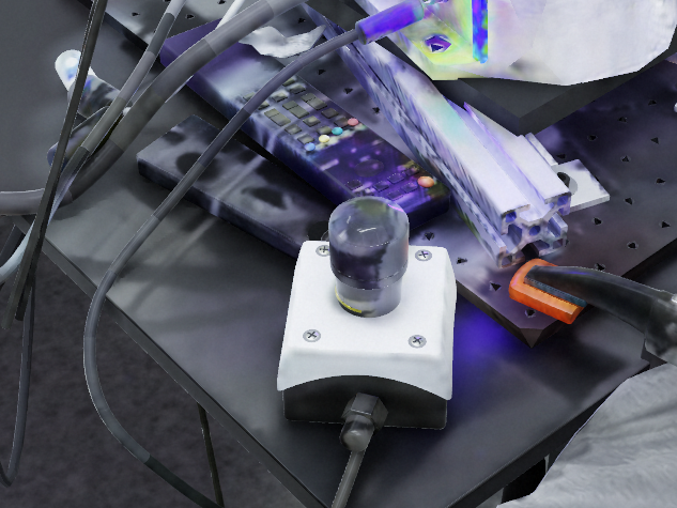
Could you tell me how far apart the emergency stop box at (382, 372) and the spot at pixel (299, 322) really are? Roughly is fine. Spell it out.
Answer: four centimetres
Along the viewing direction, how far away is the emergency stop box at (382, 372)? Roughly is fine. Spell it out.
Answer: sixty-six centimetres
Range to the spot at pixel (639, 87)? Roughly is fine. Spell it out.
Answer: eighty-seven centimetres
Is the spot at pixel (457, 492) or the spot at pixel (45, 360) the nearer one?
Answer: the spot at pixel (457, 492)
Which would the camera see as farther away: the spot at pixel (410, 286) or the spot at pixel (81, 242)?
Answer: the spot at pixel (81, 242)
